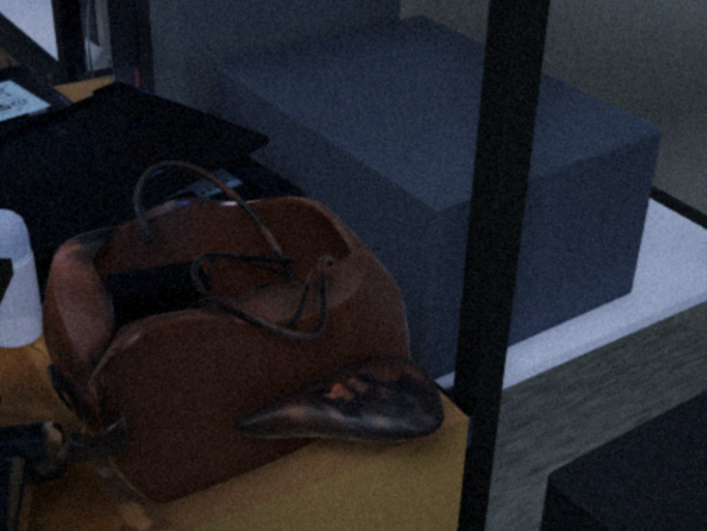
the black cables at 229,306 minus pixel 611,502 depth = -52 centimeters
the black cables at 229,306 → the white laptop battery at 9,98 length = 60 centimeters
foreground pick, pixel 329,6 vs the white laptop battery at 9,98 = the white laptop battery at 9,98
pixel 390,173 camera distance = 110 centimeters
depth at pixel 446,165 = 112 centimeters
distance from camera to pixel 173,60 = 133 centimeters
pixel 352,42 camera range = 138 centimeters
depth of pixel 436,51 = 136 centimeters
